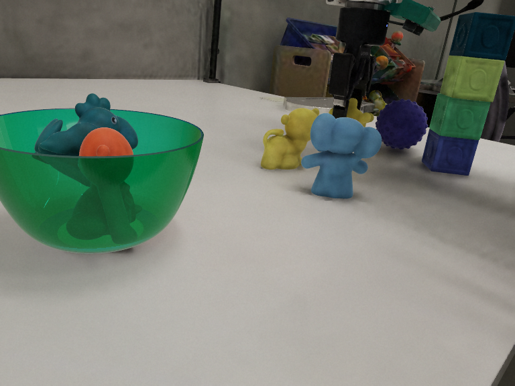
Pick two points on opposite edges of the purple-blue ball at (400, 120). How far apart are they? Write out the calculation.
Physical span ≈ 8.0 cm
Endpoints: (391, 102), (412, 145)
Apparent span = √((412 − 391)² + (145 − 102)²) = 48 px
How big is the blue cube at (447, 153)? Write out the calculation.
Physical span ≈ 7.2 cm
Endpoints: (424, 148), (473, 160)
Apparent span = √((473 − 424)² + (160 − 148)²) = 50 px
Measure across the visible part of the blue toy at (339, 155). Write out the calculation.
Physical span ≈ 8.7 cm
Endpoints: (328, 196), (351, 118)
Apparent span = √((351 − 328)² + (196 − 118)²) = 81 px
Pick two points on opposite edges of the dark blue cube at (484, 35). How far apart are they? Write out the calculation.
Physical span ≈ 7.3 cm
Endpoints: (454, 32), (512, 38)
Apparent span = √((512 − 454)² + (38 − 32)²) = 58 px
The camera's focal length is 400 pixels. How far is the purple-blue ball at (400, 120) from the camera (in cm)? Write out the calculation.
Depth = focal length × physical span ÷ apparent span = 400 × 8.0 ÷ 48 = 66.7 cm
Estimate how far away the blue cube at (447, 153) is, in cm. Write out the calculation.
Depth = focal length × physical span ÷ apparent span = 400 × 7.2 ÷ 50 = 57.6 cm
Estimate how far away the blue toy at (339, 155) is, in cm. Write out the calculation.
Depth = focal length × physical span ÷ apparent span = 400 × 8.7 ÷ 81 = 43.0 cm
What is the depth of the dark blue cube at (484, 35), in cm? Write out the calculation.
Depth = focal length × physical span ÷ apparent span = 400 × 7.3 ÷ 58 = 50.3 cm
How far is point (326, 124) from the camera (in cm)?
41.5
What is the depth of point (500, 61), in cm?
51.9
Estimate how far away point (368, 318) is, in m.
0.247
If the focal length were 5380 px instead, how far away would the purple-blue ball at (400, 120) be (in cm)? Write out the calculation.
Depth = focal length × physical span ÷ apparent span = 5380 × 8.0 ÷ 48 = 896.7 cm
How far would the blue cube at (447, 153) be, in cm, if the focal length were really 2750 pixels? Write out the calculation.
Depth = focal length × physical span ÷ apparent span = 2750 × 7.2 ÷ 50 = 396.0 cm
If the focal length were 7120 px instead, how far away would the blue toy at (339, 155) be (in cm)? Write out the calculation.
Depth = focal length × physical span ÷ apparent span = 7120 × 8.7 ÷ 81 = 764.7 cm
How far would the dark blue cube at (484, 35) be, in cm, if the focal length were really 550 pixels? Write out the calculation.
Depth = focal length × physical span ÷ apparent span = 550 × 7.3 ÷ 58 = 69.2 cm
